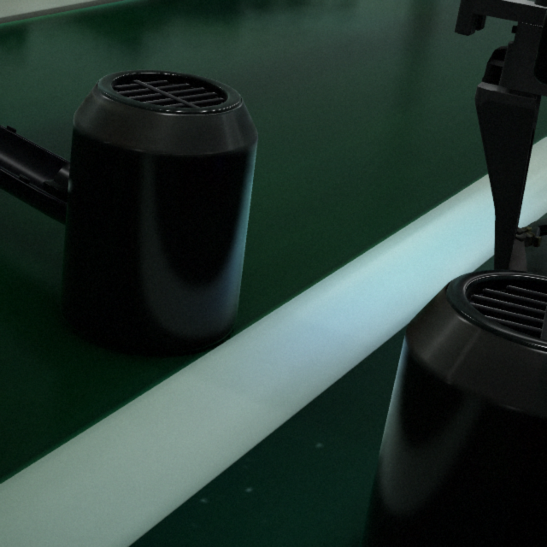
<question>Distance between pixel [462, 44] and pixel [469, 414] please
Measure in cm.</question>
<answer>The distance is about 83.5 centimetres.</answer>
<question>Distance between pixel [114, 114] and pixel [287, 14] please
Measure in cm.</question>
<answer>The distance is about 67.8 centimetres.</answer>
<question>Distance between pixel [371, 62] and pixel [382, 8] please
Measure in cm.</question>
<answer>The distance is about 22.6 centimetres.</answer>
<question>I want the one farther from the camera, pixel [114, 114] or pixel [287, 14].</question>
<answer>Looks like pixel [287, 14].</answer>
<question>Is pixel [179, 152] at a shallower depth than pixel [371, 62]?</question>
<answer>yes</answer>
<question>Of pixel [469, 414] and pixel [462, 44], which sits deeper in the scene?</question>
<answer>pixel [462, 44]</answer>
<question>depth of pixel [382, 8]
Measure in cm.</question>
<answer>120.2 centimetres.</answer>
